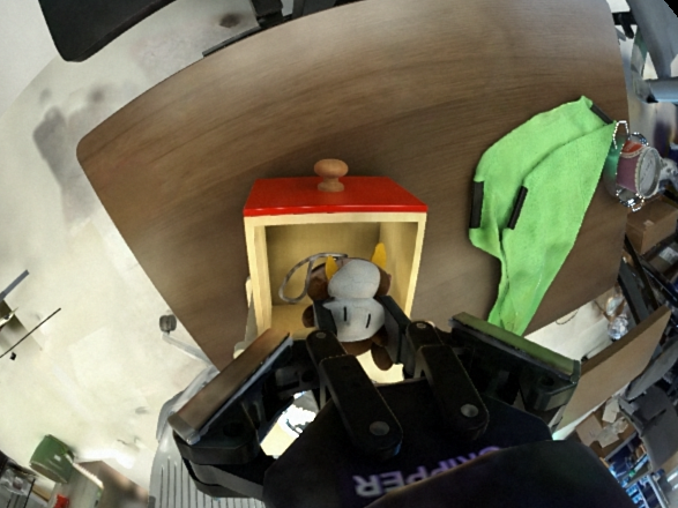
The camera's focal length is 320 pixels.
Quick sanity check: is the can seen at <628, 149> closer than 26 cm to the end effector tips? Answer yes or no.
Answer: No
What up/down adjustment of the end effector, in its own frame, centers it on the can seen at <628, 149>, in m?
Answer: Up 0.155 m
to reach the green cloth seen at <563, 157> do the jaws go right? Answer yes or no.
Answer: Yes
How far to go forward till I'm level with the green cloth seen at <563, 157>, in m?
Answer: 0.109 m
